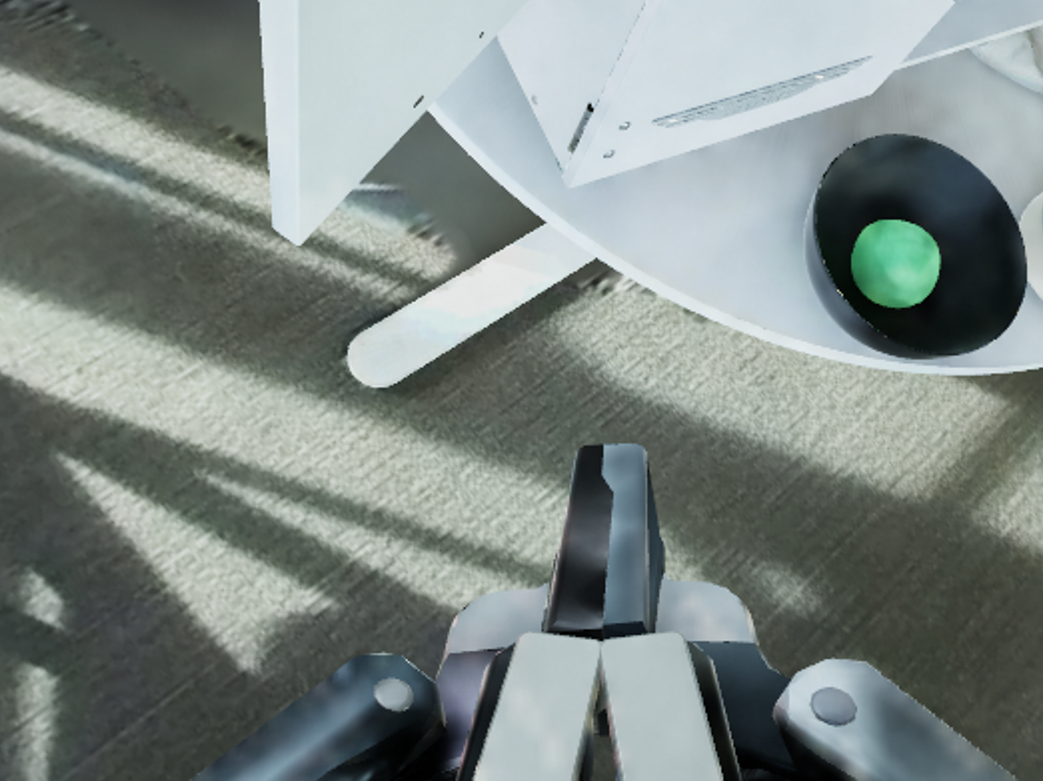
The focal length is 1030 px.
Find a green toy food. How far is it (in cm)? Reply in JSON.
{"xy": [910, 274], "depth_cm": 71.0}
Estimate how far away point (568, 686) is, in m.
0.104
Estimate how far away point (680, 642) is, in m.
0.108
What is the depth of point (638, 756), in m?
0.097
